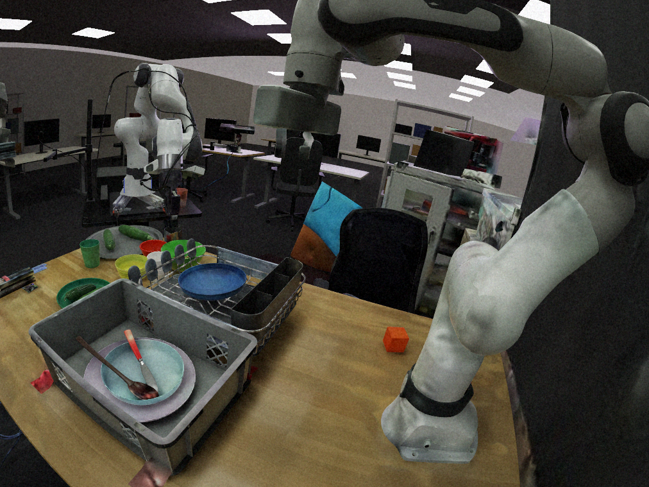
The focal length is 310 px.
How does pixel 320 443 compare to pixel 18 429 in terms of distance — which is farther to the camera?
pixel 18 429

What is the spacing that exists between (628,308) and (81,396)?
1012mm

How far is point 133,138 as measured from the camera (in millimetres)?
1208

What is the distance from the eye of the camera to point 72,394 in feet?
1.394

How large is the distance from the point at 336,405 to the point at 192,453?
308 millimetres

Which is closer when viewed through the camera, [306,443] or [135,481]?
[135,481]

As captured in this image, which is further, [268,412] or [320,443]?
[268,412]

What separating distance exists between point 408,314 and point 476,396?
1.233ft

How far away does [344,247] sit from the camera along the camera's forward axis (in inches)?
54.63

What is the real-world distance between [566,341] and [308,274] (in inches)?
91.54

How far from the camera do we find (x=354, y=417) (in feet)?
1.905

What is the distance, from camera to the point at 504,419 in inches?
23.36

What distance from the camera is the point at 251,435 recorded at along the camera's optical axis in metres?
0.494

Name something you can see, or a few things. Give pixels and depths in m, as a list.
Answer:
- blue plate (204, 276): 0.838 m
- grey plastic bin (176, 320): 0.626 m
- dish rack (259, 269): 0.921 m
- red tape (145, 486): 0.335 m

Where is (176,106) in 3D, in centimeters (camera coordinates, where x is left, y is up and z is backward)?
(52.5, 49.9, -97.2)

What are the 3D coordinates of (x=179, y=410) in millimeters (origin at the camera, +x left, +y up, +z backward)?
(268, -323, -498)

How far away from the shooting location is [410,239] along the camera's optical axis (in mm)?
1333

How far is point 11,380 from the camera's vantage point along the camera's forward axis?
381 millimetres
